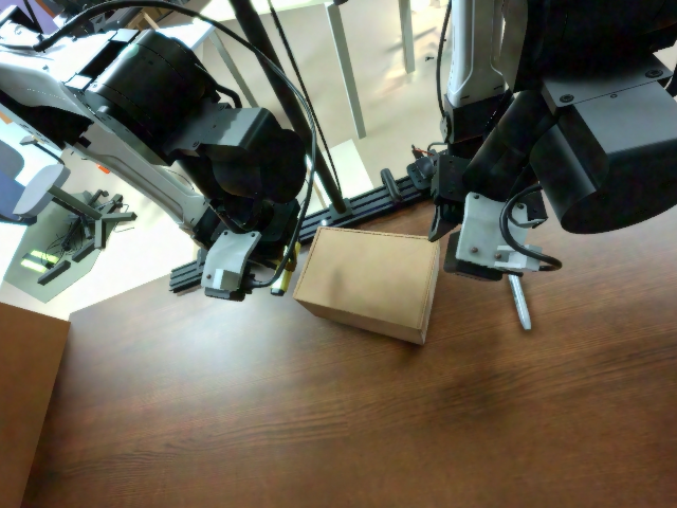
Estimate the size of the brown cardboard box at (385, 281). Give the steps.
Actual size ≈ 19.9 cm
Opposite edges: (304, 263), (434, 293)
Apparent size = √((434 - 304)² + (293 - 263)²) = 133 px
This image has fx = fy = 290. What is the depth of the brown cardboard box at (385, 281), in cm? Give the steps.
Depth = focal length · actual size / apparent size = 290 · 19.9 / 133 = 43.4 cm
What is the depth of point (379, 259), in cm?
43.5
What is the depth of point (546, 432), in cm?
35.2
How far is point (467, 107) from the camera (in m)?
0.402
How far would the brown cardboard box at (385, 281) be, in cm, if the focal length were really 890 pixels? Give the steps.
Depth = focal length · actual size / apparent size = 890 · 19.9 / 133 = 133.2 cm
